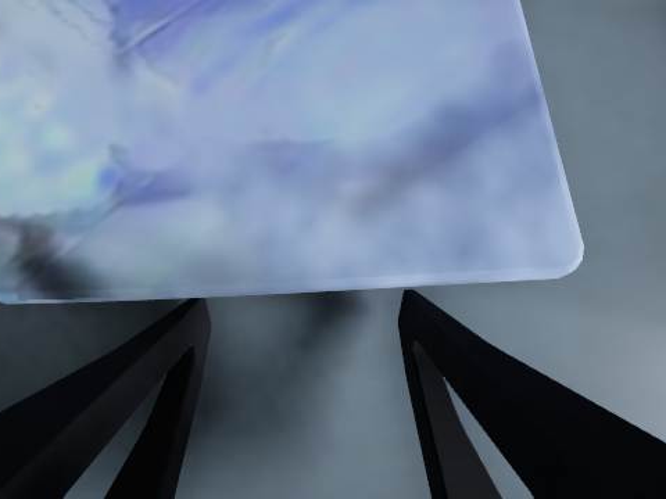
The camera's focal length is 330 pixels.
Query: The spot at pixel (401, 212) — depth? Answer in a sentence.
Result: The spot at pixel (401, 212) sits about 78 mm away.
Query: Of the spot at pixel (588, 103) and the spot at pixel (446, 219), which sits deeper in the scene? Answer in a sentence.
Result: The more distant is the spot at pixel (588, 103).
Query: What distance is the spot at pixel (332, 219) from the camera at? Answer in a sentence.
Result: It's about 76 mm away.
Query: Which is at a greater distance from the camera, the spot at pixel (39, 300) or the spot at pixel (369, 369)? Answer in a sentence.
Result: That would be the spot at pixel (369, 369).
